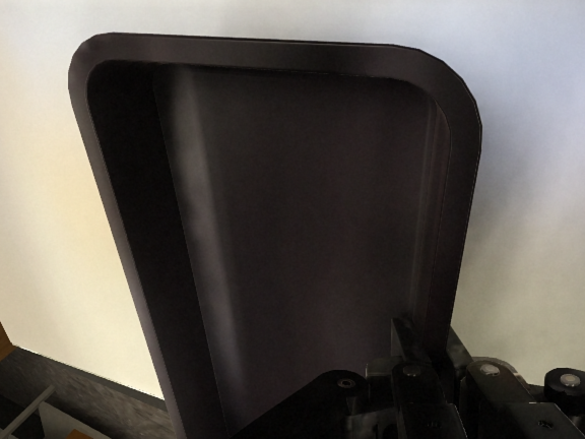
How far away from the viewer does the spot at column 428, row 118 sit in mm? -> approximately 127 millimetres
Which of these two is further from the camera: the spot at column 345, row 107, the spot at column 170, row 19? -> the spot at column 170, row 19
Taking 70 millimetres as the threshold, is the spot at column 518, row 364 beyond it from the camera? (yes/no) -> yes
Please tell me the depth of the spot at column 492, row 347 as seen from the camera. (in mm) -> approximately 181 millimetres
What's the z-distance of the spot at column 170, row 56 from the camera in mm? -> approximately 121 millimetres
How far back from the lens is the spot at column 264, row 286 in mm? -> approximately 188 millimetres
